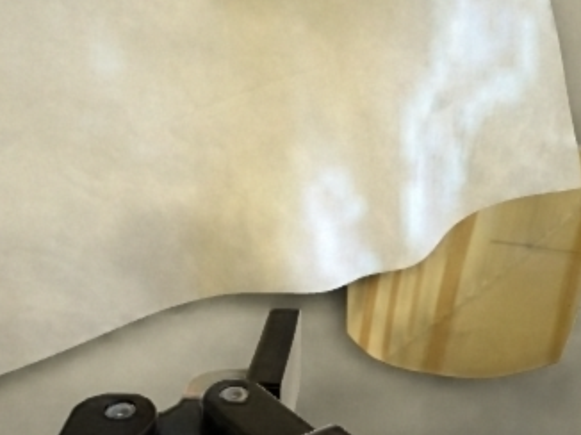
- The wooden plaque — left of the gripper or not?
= no
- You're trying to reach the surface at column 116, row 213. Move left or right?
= left
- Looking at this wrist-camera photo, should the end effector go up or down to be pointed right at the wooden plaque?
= up
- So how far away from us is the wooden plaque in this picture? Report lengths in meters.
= 0.170
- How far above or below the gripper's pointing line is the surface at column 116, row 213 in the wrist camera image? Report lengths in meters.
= 0.029 up
